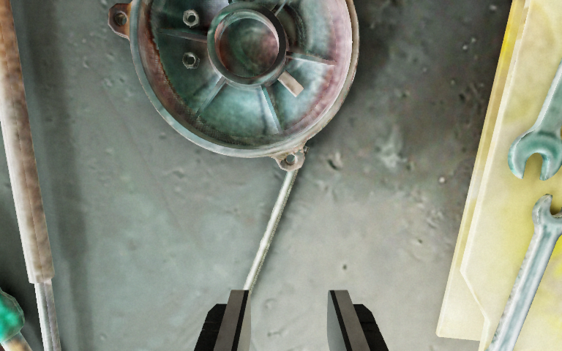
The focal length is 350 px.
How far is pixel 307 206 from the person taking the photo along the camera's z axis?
21.4 centimetres

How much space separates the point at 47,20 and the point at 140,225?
12.2cm

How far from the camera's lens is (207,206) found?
21.1 cm

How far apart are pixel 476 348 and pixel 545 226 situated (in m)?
0.117

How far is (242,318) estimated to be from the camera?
114 millimetres

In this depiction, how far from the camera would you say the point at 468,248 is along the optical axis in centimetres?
17.1

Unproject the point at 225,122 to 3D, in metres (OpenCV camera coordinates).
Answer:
(-0.031, -0.029, 0.196)

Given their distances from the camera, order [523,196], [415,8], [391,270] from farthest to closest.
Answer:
1. [391,270]
2. [415,8]
3. [523,196]

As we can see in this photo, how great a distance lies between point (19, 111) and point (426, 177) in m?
0.226

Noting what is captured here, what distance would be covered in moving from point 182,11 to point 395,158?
0.144 m

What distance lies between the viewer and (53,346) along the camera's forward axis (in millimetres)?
204

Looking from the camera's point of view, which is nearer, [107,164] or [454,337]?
[107,164]

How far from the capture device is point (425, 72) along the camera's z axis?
8.02 inches

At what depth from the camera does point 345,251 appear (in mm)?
220

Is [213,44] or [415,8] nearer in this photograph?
[213,44]

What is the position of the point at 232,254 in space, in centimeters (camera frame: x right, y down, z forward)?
(-3.0, 4.9, 21.7)

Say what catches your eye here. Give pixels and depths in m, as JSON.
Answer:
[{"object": "spanner", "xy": [501, 339], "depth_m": 0.174}, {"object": "small nut", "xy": [195, 23], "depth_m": 0.183}, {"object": "small rectangular block", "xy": [286, 78], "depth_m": 0.189}, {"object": "long screwdriver", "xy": [31, 215], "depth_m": 0.187}, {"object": "yellow slab", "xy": [485, 271], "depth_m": 0.172}]

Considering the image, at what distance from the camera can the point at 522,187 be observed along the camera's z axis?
166mm
